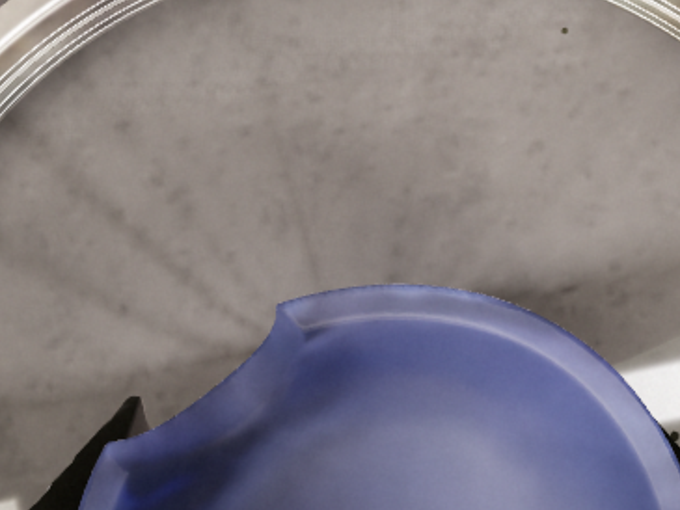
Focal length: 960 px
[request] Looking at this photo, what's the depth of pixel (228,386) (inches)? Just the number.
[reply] 3.9
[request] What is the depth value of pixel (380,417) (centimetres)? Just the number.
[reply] 9.9
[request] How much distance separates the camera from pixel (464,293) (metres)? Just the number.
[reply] 0.090
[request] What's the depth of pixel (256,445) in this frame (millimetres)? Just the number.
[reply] 99
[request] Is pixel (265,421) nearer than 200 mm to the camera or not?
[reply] Yes.
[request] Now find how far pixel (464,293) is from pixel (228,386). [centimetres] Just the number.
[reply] 2.6
